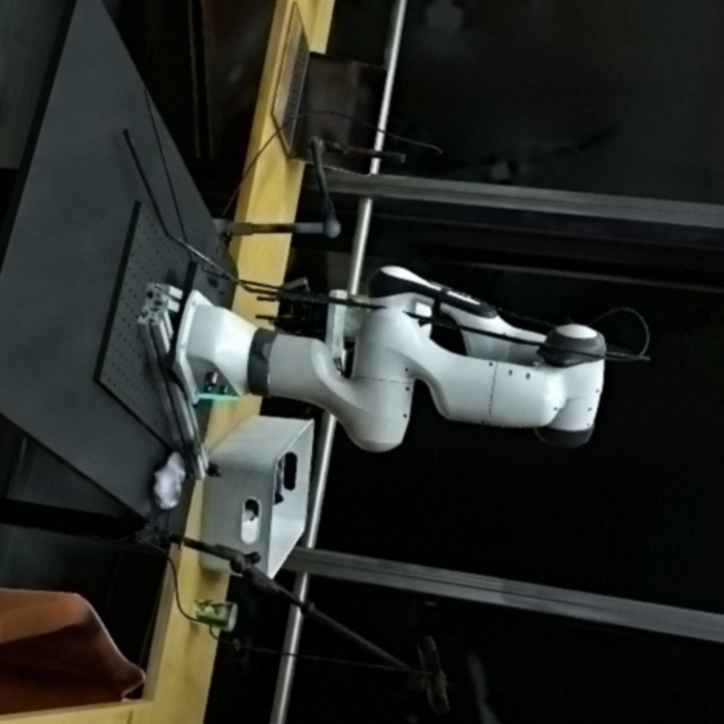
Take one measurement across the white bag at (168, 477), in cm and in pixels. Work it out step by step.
True span ≈ 9.5 cm
Edge pixels: (168, 457), (168, 508)
Span in pixels = 508 - 457 = 51 px
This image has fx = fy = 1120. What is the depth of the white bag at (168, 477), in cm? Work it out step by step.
Distance from the camera = focal length · true span / span in pixels = 1120 · 9.5 / 51 = 208.6 cm
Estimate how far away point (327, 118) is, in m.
2.82
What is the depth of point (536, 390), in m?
1.86
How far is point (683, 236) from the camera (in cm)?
290.9
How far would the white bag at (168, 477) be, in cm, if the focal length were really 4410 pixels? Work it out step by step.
Distance from the camera = focal length · true span / span in pixels = 4410 · 9.5 / 51 = 821.5 cm
